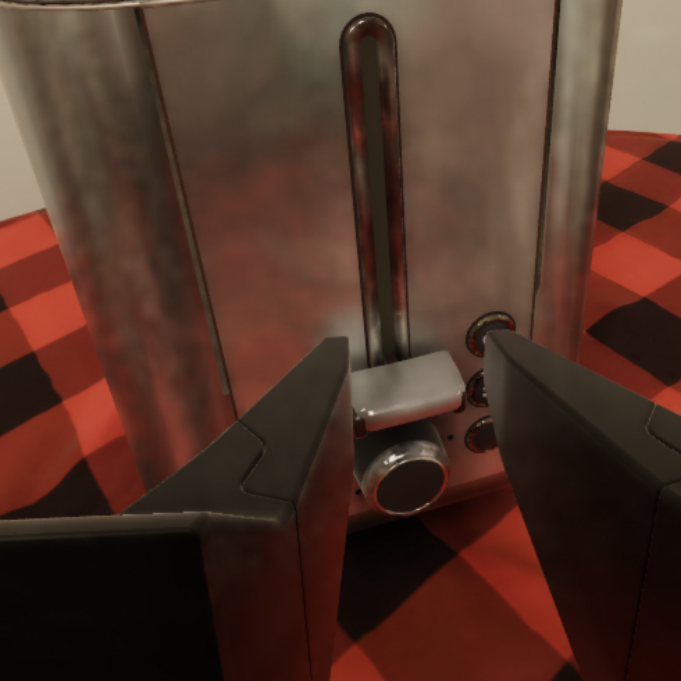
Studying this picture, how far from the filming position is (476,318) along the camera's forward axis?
6.47 inches

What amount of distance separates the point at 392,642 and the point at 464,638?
0.067 ft

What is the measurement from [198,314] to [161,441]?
0.044 metres

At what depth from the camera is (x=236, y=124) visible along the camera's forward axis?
0.399 feet

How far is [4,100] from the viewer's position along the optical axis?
0.426 metres

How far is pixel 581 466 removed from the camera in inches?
2.85

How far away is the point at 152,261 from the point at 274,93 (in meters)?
0.044

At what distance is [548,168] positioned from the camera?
14.8 cm

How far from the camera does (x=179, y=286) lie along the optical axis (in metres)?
0.140

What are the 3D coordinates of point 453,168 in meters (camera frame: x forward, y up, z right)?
(0.138, 0.039, 0.026)

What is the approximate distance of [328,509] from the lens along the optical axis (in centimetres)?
7.7

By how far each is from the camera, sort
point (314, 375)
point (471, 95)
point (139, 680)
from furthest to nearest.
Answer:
point (471, 95) → point (314, 375) → point (139, 680)

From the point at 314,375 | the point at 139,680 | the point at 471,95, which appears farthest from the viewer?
the point at 471,95

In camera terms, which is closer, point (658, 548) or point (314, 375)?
point (658, 548)

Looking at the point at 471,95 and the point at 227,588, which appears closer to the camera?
the point at 227,588

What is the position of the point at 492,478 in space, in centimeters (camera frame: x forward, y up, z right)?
(20.6, -4.3, 4.9)

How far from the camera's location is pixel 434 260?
0.151m

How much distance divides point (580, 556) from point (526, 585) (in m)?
0.131

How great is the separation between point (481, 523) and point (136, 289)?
0.138 metres

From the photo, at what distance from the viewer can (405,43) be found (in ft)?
0.394

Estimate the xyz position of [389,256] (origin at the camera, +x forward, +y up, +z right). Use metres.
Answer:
(0.147, 0.020, 0.012)

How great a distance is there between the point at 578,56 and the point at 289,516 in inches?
4.79
